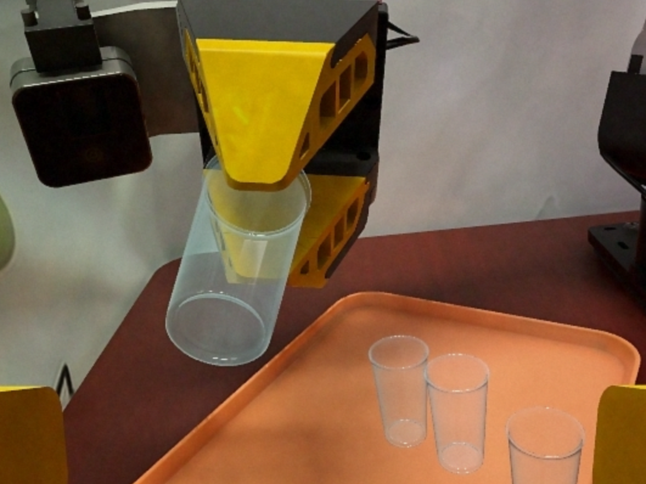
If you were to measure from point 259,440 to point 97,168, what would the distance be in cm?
19.6

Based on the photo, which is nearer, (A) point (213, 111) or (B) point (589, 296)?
(A) point (213, 111)

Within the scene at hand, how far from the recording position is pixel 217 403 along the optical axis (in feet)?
1.31

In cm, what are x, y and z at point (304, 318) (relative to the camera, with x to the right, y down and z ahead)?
(-1.4, 6.0, 48.7)

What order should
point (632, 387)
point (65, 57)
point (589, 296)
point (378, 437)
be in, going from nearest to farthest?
point (632, 387) → point (65, 57) → point (378, 437) → point (589, 296)

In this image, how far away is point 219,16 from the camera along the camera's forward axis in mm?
169

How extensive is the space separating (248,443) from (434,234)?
0.32 meters

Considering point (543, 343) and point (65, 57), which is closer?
point (65, 57)

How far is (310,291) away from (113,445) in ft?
0.69

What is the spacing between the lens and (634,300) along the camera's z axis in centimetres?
44.9

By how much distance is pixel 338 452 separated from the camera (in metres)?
0.34

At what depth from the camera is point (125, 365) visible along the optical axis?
1.495 ft

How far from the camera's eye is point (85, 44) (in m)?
0.21

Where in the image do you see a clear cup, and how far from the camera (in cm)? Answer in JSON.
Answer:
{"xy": [251, 224], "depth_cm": 14.6}

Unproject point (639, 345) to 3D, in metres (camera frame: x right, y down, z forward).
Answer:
(0.206, 0.068, 0.398)

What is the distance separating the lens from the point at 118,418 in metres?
0.40

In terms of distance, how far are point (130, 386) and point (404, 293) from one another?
0.22 m

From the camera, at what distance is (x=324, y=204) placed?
20.4cm
